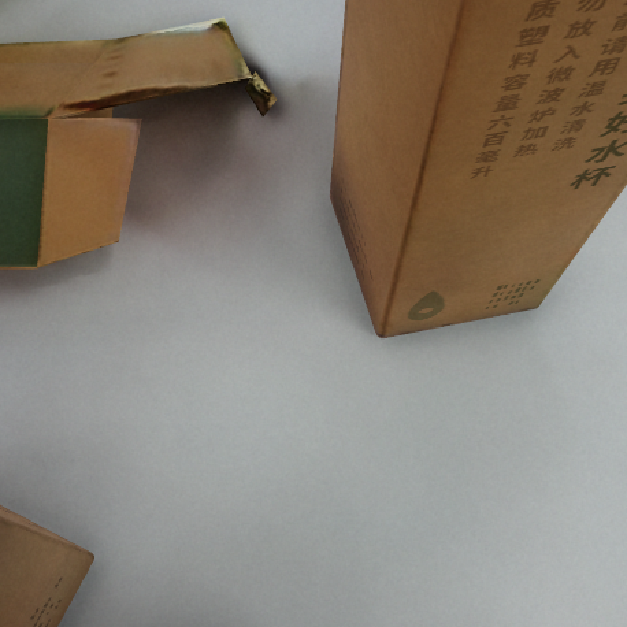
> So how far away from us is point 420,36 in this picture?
18.3 cm
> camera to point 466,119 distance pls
19.0 cm
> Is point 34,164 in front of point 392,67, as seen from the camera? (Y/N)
N
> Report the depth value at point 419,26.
18.2 cm
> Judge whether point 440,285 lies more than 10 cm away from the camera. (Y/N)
Y
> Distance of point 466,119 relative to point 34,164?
17.2 cm
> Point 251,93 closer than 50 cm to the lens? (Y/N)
Y
